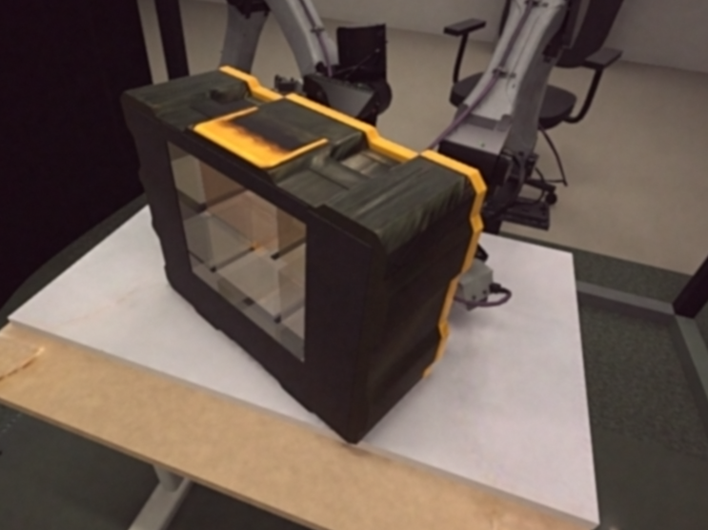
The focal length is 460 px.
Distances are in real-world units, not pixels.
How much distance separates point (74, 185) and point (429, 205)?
1.572 meters

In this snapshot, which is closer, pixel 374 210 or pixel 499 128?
pixel 374 210

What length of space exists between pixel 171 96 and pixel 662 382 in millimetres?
1628

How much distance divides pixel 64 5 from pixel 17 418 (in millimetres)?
1198

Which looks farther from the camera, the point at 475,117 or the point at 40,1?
the point at 40,1

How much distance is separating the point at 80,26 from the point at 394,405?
1.529 meters

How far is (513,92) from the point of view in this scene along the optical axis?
1.795ft

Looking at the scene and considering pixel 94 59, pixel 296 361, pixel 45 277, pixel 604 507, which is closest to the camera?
pixel 296 361

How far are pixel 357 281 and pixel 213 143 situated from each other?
19.6cm

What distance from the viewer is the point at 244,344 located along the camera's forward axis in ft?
2.002

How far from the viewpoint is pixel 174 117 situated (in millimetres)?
491

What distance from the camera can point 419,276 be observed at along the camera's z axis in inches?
15.51

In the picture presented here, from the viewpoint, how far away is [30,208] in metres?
1.403

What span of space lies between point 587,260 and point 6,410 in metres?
2.099

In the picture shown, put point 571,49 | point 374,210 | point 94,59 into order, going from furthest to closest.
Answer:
point 571,49 → point 94,59 → point 374,210

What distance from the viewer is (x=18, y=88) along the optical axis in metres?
1.296

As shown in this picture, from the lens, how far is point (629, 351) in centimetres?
157.9

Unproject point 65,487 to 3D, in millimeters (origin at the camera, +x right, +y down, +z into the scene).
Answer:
(-699, 539, 1076)

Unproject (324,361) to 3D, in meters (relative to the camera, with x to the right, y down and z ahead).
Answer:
(-0.032, 0.101, 0.482)

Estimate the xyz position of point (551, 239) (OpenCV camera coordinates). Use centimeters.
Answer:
(86.1, -11.2, 206.1)

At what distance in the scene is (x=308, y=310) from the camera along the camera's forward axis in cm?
45.7

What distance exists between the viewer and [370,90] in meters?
0.578

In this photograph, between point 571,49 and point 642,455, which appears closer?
point 642,455
